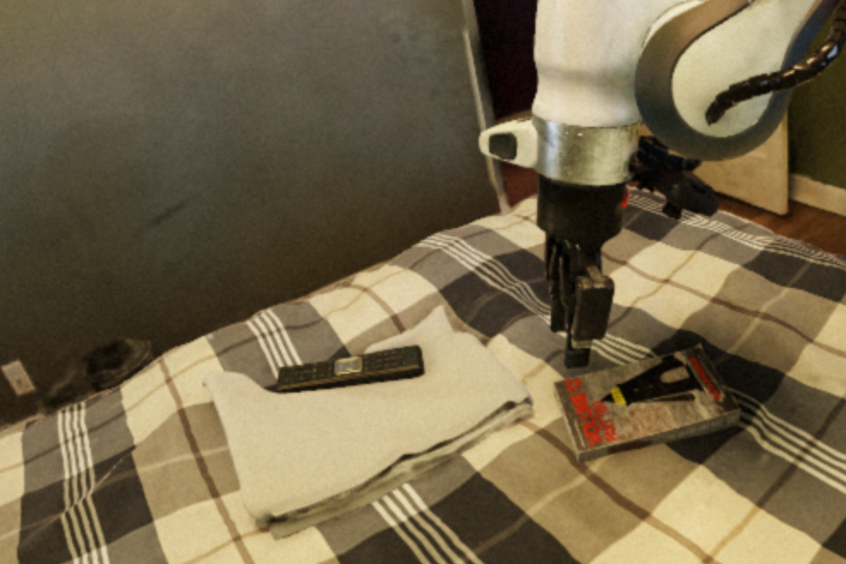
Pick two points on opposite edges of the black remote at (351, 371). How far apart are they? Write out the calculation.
True size ≈ 18.6 cm
Endpoints: (276, 384), (423, 360)
Apparent size = √((423 − 276)² + (384 − 360)²) = 149 px
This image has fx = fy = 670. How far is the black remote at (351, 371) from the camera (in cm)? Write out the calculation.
Depth = focal length × true size / apparent size = 670 × 18.6 / 149 = 83.6 cm
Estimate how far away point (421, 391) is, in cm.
75.8
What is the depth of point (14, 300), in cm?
171.6
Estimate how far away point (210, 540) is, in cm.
57.7
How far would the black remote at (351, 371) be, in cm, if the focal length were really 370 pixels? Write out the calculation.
Depth = focal length × true size / apparent size = 370 × 18.6 / 149 = 46.2 cm
